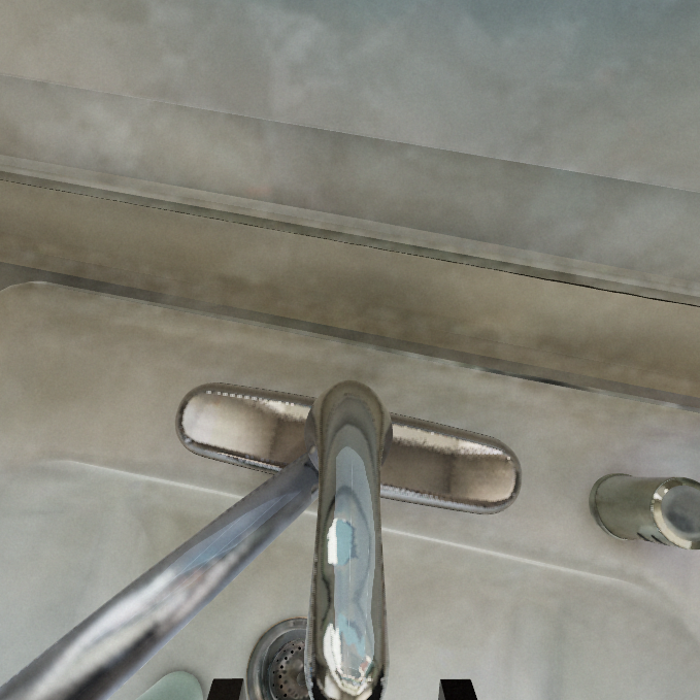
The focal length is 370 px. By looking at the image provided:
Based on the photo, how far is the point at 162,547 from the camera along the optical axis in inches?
16.10

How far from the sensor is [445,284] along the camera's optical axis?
0.26 metres

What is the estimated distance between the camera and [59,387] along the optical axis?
28.0 cm

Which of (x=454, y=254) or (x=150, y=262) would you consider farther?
(x=150, y=262)

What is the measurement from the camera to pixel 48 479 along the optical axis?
0.30 metres

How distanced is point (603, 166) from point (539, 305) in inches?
4.76

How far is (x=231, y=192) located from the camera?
0.791ft

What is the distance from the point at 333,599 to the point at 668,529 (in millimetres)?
229

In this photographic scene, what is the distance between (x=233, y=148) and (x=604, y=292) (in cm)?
23.0

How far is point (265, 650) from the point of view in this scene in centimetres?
38.3

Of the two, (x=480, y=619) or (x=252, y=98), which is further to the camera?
(x=480, y=619)

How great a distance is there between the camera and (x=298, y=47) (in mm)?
137

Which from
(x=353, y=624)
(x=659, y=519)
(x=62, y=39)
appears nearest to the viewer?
(x=353, y=624)

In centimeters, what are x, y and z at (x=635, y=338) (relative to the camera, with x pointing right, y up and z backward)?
(20.5, 0.4, -28.0)

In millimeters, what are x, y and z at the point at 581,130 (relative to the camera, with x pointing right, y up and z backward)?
(81, 75, -145)

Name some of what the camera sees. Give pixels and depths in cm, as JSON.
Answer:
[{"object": "chrome air gap cap", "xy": [668, 505], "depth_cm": 21.4}, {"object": "silver faucet", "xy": [460, 456], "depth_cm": 25.8}]

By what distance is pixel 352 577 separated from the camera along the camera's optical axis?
0.09 m

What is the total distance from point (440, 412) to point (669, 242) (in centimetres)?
16.2
